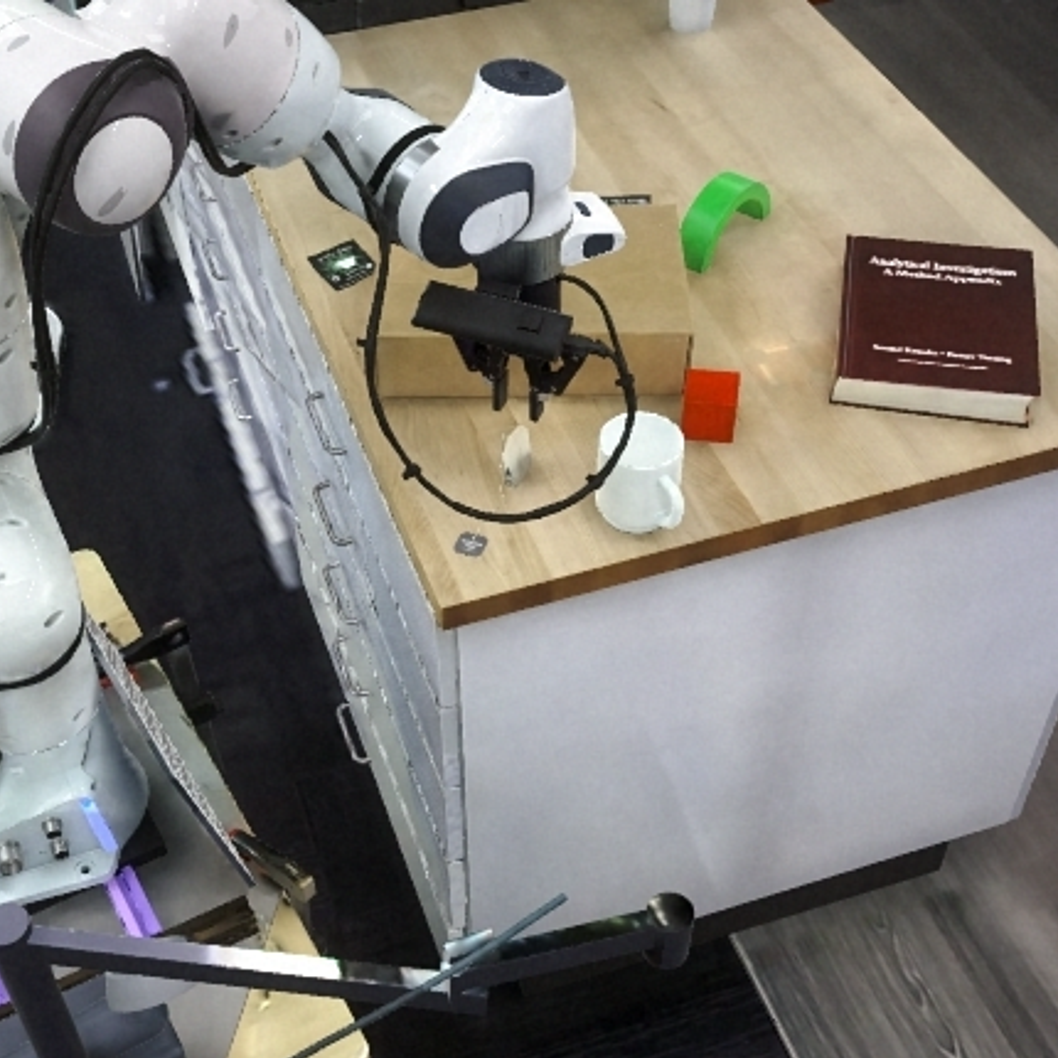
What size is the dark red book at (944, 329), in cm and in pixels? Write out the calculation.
Real span ≈ 19.8 cm
Edge pixels: (839, 318), (1038, 339)
Apparent span = √((1038 - 839)² + (339 - 318)²) = 200 px
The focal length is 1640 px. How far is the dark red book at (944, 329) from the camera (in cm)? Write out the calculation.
Distance = focal length × real span / apparent span = 1640 × 19.8 / 200 = 162.4 cm
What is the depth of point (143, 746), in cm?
151.9
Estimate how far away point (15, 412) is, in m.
1.084
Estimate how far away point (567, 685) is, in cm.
169.2
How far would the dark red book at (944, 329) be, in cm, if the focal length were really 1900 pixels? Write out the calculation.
Distance = focal length × real span / apparent span = 1900 × 19.8 / 200 = 188.1 cm
